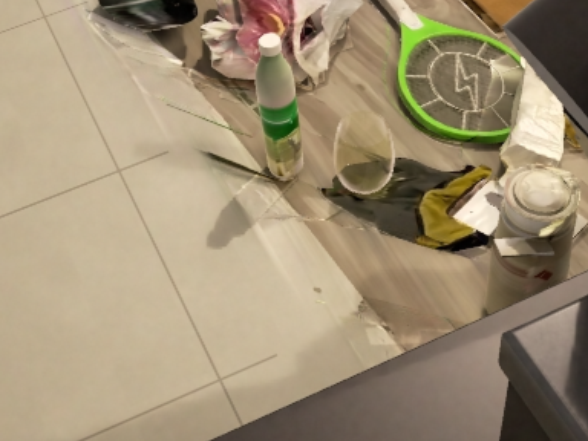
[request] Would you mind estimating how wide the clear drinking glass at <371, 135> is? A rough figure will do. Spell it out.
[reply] Eight centimetres
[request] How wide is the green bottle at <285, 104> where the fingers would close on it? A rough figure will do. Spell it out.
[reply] Five centimetres
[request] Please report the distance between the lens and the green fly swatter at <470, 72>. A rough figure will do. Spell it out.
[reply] One hundred sixty-seven centimetres
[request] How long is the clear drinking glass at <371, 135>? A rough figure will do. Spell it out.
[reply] Twelve centimetres
